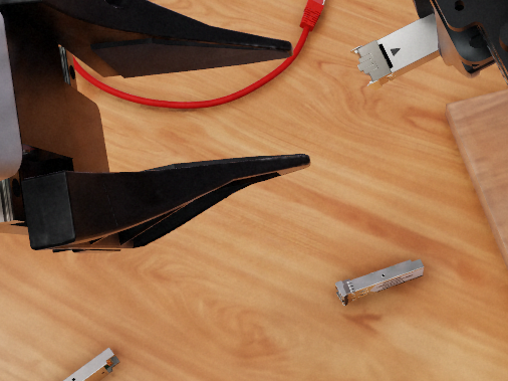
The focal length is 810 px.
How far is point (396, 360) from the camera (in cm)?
49.3
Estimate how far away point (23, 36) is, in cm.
25.0
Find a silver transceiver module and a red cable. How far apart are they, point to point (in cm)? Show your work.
Silver transceiver module: at (411, 55), depth ≈ 27.9 cm
Red cable: at (294, 55), depth ≈ 61.9 cm
Difference in the image plane ≈ 8.8 cm
Depth difference = 61.9 − 27.9 = 34.0 cm
Total distance = √(difference in the image plane² + depth difference²) = √(8.8² + 34.0²) = 35.1 cm
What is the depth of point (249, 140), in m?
0.584
